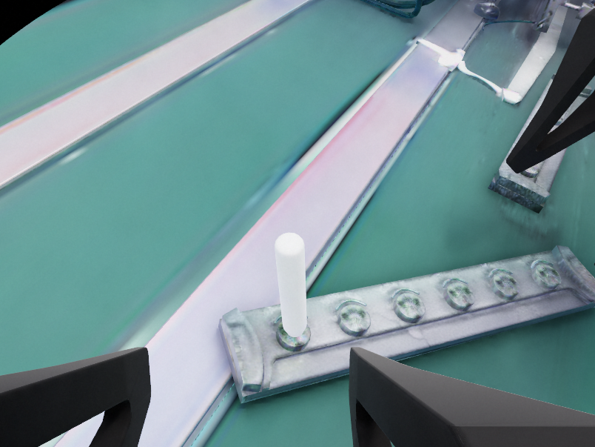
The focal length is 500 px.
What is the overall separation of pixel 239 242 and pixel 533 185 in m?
0.21

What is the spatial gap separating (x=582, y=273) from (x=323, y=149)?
180 mm

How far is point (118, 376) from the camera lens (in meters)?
0.10

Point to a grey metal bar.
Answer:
[390, 331]

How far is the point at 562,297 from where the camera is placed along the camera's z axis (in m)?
0.29

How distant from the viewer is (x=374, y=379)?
0.09m

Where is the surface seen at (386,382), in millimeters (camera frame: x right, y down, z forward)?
(14, 25, 80)

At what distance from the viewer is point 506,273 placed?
11.38 inches

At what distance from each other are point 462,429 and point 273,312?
191mm

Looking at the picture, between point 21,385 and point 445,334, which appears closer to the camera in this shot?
point 21,385

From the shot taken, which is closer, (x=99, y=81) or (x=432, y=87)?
(x=99, y=81)

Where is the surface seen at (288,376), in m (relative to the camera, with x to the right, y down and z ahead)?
(-0.004, 0.067, 0.221)

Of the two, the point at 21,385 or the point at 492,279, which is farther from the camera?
the point at 492,279

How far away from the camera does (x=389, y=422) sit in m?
0.08

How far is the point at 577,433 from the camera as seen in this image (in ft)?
0.16

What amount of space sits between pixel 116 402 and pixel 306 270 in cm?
17.6

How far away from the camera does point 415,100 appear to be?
42.4cm

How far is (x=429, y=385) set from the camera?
0.07 metres
